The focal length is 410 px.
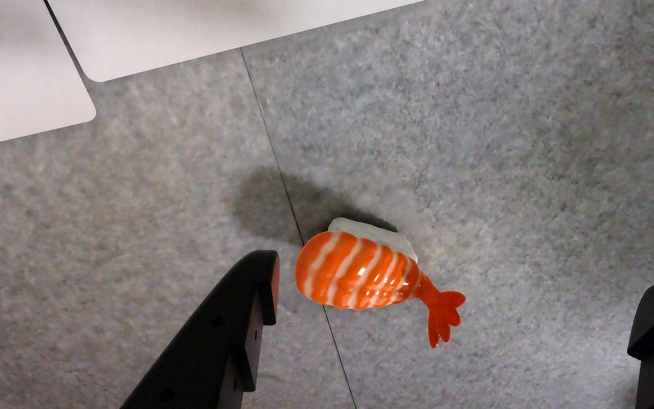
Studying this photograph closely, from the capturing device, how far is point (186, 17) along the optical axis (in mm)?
94

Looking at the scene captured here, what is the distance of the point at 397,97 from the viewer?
111 millimetres

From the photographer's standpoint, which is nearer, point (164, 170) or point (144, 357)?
point (164, 170)

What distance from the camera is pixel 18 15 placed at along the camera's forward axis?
9.0 centimetres

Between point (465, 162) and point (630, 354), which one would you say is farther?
point (465, 162)

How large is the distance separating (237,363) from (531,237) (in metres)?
0.118

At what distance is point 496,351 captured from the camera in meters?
0.162

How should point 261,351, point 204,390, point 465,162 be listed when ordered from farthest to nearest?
1. point 261,351
2. point 465,162
3. point 204,390

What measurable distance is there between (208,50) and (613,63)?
111mm

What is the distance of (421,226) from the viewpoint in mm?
131

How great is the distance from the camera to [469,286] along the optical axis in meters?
0.145

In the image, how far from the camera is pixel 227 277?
0.058m

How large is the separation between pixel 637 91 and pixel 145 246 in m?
0.153

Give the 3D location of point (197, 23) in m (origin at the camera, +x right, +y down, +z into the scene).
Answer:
(-0.030, -0.042, 0.095)

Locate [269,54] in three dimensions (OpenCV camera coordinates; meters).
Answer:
(-0.015, -0.038, 0.102)

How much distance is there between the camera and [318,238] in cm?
10.5

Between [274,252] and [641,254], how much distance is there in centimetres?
14.9
